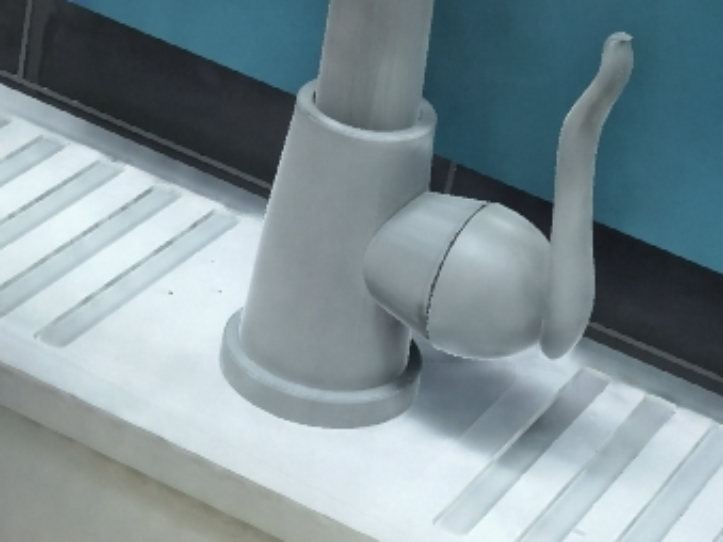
Estimate depth: the grey faucet spout seen at 389,77. I need it in millimeters. Number only.
583
What distance separates the grey faucet lever seen at 495,306 from the camera? I need it in millimeters. Number only.
583
Distance of the point at 50,297 from the lens? I need it in millimeters. Number only.
641
distance camera the point at 576,415
I need it in millimeters. Number only.
642
Depth estimate for the point at 365,289, please. I need it in millimeters. Number only.
602
Between the grey faucet spout seen at 389,77 and the grey faucet lever seen at 495,306, how far is it? I need it in millimeters. Number only.
57
what is distance between the point at 715,52 and the point at 365,289
I need it in millimeters. Number only.
97
